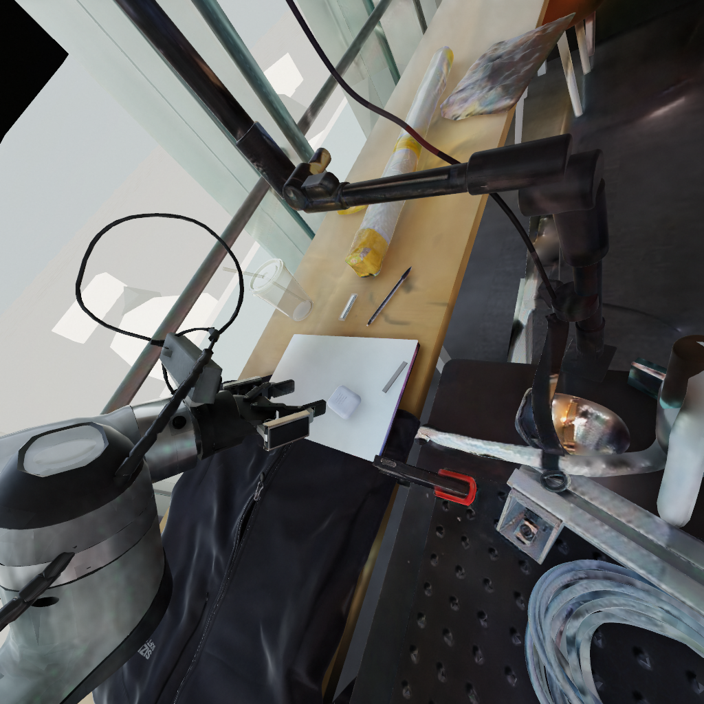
Q: Of the two, the grey cable coil at (554, 636) and the long roll at (372, 246), which one is farther back?
[A] the grey cable coil [B] the long roll
A: B
Q: depth of pixel (164, 357)
[A] 38.1 centimeters [B] 58.4 centimeters [C] 24.8 centimeters [D] 16.1 centimeters
A: A
Q: Is the small white block at (350, 401) less than 28 centimeters out from the lens?
[A] Yes [B] No
A: B
Q: Estimate the distance that separates the long roll at (372, 246) and the grey cable coil at (554, 636).
[A] 119.7 centimeters [B] 242.6 centimeters [C] 59.0 centimeters
A: C
Q: is pixel (342, 556) closer than 20 centimeters to the camera
[A] No [B] Yes
A: A
